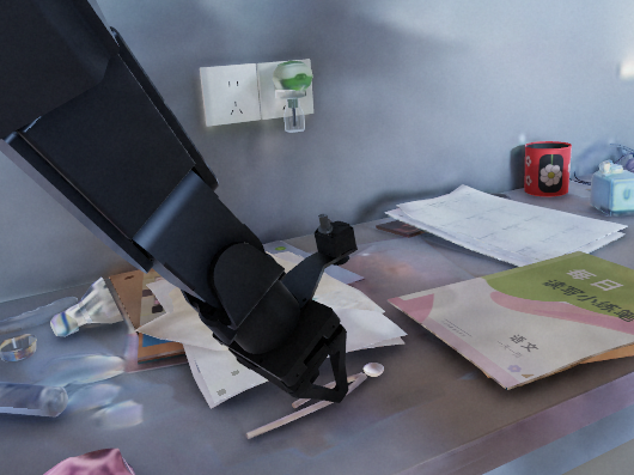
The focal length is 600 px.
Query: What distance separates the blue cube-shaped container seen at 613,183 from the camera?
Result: 97 centimetres
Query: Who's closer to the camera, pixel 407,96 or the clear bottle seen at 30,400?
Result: The clear bottle seen at 30,400
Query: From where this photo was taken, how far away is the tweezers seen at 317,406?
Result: 53 centimetres
